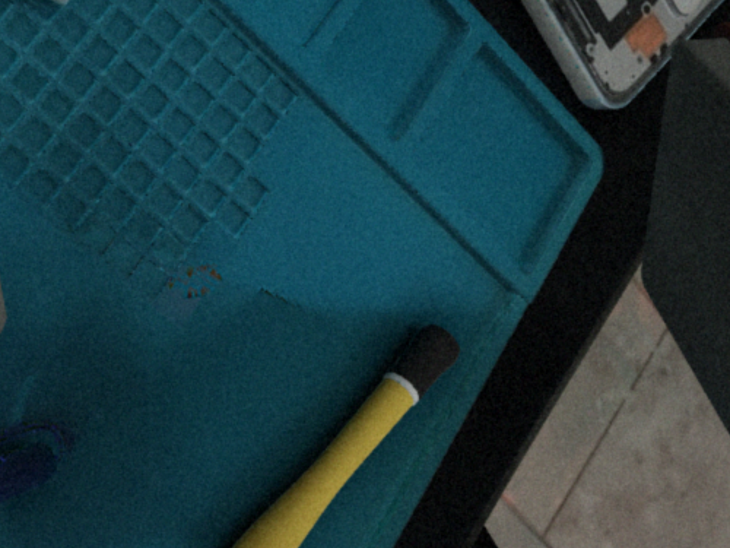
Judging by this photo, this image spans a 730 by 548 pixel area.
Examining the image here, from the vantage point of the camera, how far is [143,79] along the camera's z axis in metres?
0.243

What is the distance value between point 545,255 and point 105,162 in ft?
0.418

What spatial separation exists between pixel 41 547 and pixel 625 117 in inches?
8.22

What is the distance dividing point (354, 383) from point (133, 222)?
0.071 meters

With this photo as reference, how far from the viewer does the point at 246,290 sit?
257 mm

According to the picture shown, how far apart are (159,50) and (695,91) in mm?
194

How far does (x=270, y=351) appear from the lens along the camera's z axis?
0.261m

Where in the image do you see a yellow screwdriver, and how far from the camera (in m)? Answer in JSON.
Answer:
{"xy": [311, 490], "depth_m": 0.254}

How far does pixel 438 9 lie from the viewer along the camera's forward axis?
28.9 cm

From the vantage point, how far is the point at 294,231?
26.4cm

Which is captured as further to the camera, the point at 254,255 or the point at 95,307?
the point at 254,255

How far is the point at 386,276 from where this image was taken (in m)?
0.280

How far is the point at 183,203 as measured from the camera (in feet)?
0.811

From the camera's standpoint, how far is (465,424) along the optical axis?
0.980 feet

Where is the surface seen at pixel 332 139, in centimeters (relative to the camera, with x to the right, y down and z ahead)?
(-0.8, -3.4, 27.0)

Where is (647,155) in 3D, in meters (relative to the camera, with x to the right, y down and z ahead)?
(0.085, -0.036, 0.339)
